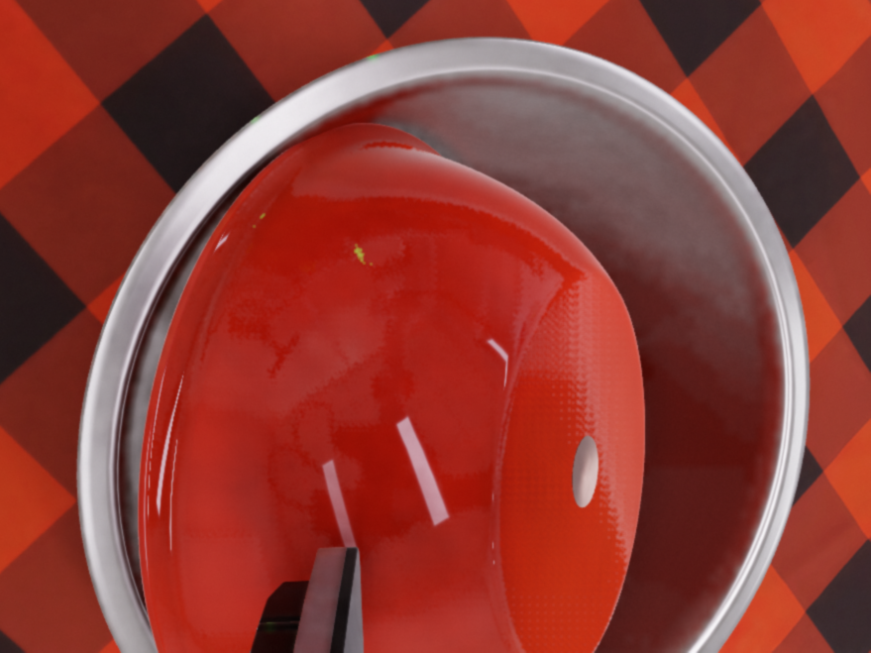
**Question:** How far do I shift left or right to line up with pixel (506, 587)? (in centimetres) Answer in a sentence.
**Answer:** The off-center distance of pixel (506, 587) from the gripper centerline is 1.7 centimetres left.

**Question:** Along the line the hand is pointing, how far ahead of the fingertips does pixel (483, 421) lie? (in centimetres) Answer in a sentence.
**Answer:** In the gripper's forward direction, the gap from the tips to pixel (483, 421) measures 1.2 centimetres.

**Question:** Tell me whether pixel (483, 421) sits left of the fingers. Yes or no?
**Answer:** yes

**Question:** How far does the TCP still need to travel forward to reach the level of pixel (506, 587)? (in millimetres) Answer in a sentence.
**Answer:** The gripper's remaining advance to be level with pixel (506, 587) is 11 millimetres.

